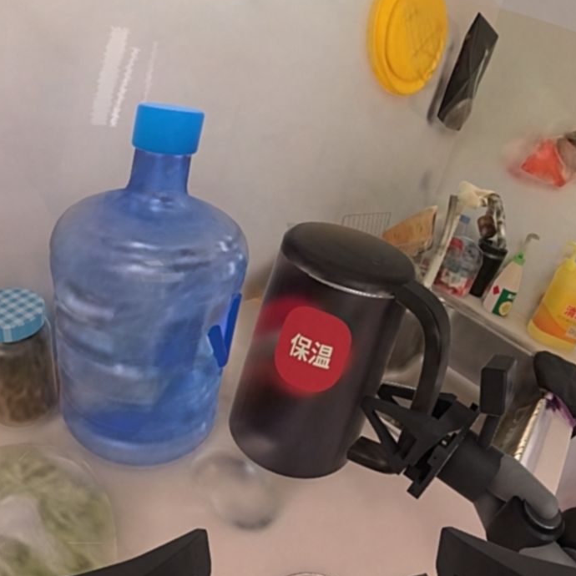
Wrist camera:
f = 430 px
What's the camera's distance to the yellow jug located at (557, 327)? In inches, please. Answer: 36.8
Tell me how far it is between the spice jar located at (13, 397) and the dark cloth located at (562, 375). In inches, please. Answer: 37.7
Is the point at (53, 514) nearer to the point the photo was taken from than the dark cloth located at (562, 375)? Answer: yes
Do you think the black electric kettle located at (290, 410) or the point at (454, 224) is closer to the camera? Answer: black electric kettle located at (290, 410)
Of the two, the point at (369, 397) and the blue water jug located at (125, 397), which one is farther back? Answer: point at (369, 397)
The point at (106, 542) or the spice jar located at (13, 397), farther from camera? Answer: spice jar located at (13, 397)
